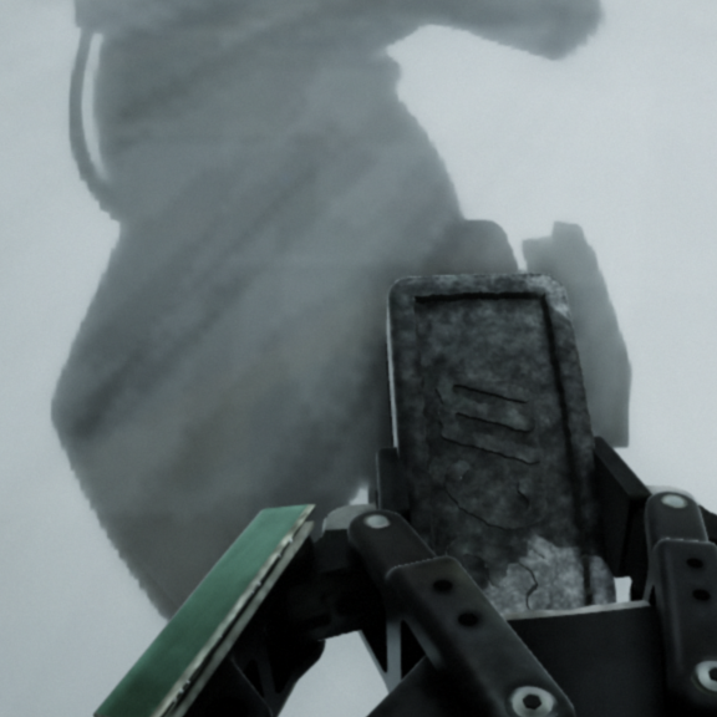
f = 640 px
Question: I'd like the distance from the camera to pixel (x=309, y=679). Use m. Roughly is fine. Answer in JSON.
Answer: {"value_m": 0.16}

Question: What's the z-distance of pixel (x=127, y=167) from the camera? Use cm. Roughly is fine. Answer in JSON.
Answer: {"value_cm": 24}

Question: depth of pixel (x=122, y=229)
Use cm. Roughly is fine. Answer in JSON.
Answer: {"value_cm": 23}

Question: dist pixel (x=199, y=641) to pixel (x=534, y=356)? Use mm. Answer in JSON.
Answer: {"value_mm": 117}

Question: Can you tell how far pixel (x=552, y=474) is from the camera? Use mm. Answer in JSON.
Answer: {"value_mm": 152}

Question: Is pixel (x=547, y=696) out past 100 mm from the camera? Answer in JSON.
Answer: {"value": false}

